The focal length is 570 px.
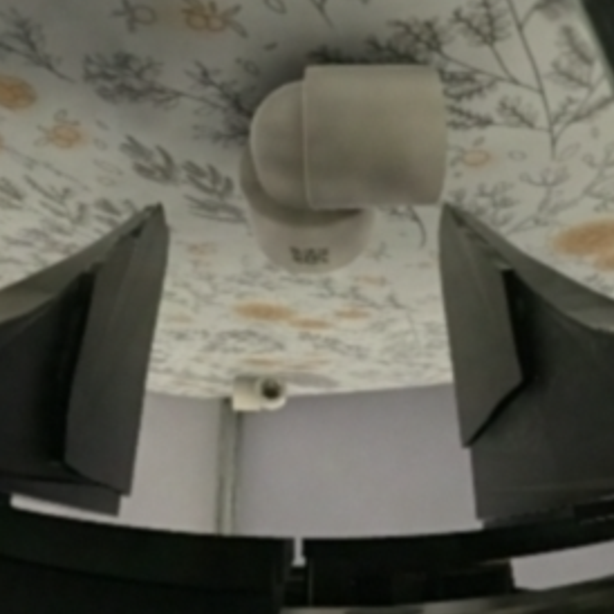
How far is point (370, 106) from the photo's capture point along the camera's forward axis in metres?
0.112

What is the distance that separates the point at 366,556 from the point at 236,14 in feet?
0.360

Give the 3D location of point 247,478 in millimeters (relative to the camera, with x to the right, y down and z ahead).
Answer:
(-94, 280, 892)

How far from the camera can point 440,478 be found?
68.9 cm

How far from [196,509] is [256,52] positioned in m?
0.837

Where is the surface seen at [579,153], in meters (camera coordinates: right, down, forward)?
(0.088, -0.046, 0.163)

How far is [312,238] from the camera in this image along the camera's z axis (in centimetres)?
13.9

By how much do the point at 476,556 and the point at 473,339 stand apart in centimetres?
5.3

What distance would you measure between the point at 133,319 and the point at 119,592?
100mm

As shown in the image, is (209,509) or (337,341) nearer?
(337,341)

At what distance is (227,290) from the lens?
31.5cm

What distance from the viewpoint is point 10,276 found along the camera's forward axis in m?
0.318

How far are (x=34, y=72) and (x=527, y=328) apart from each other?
0.136 metres

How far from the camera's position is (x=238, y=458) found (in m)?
0.894

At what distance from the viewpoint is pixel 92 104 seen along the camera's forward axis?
0.483 ft

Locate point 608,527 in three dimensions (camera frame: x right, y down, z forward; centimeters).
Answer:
(4.5, 3.5, 7.4)

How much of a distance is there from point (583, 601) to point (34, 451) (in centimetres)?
8.1

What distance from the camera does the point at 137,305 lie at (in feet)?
0.415

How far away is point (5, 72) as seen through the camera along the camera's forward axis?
13.2 cm
